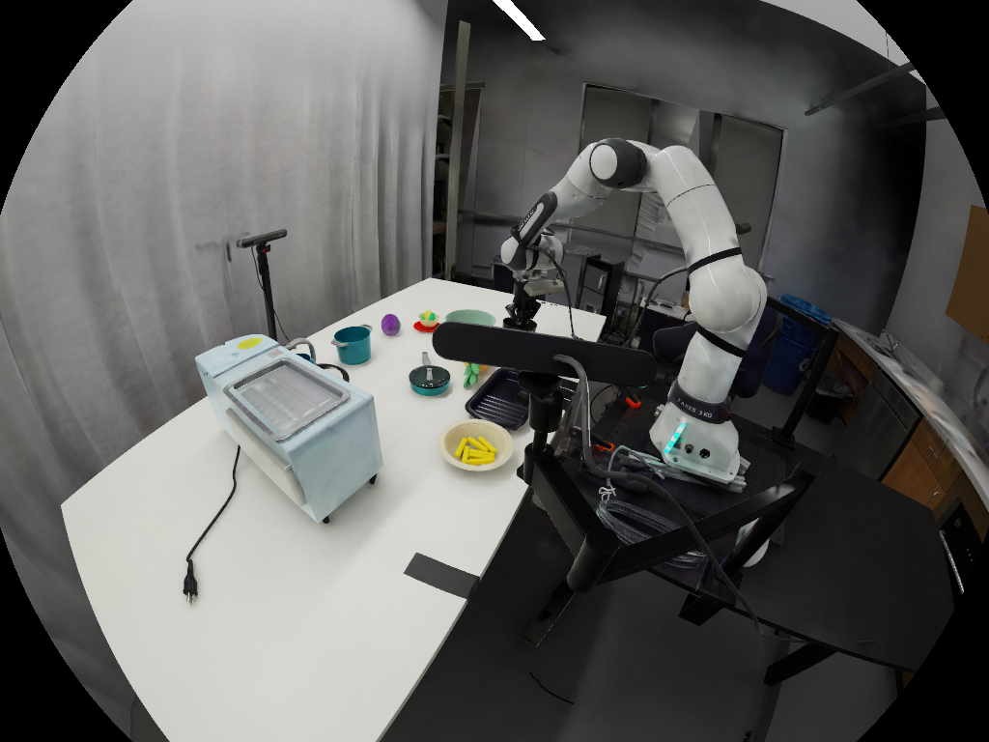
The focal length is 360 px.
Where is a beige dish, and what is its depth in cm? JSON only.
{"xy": [454, 437], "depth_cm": 77.1}
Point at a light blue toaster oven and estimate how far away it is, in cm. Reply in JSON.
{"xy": [343, 445], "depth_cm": 53.7}
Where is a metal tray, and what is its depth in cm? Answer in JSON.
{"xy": [286, 407], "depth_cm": 52.7}
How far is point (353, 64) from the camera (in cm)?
101.9
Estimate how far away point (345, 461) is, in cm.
55.1
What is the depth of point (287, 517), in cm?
55.3
